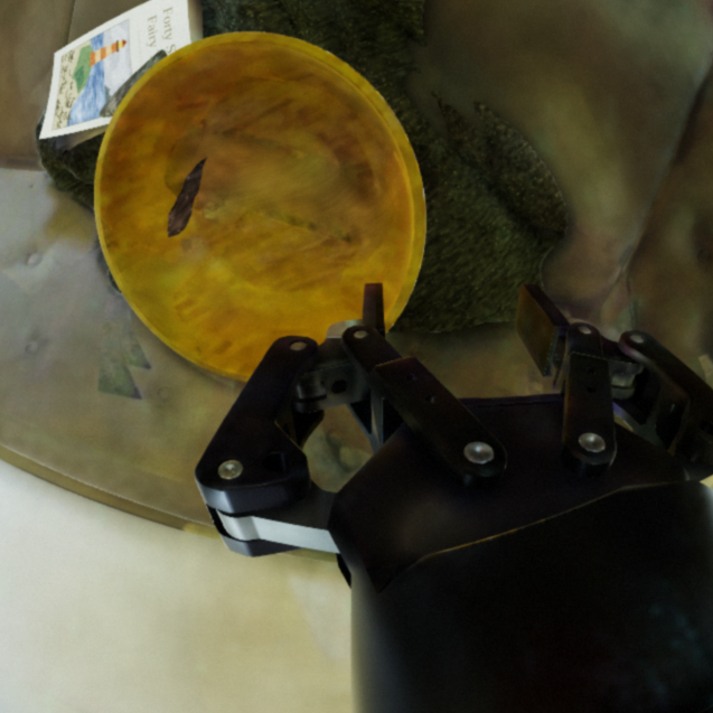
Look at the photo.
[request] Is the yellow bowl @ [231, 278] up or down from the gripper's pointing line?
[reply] Down
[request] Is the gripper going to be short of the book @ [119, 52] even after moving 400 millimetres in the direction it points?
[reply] No
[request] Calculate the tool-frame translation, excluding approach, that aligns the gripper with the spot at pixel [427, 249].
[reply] Right: 25 millimetres, then down: 61 millimetres
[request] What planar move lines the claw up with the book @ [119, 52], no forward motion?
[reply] Left: 284 millimetres, then up: 166 millimetres
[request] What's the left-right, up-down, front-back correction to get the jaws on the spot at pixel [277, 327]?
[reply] Left: 123 millimetres, then down: 120 millimetres, then forward: 188 millimetres
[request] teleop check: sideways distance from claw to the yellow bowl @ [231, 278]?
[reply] Left: 176 millimetres
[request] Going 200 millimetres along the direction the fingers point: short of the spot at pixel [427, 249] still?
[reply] Yes
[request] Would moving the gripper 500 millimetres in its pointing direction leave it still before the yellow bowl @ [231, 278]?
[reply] No
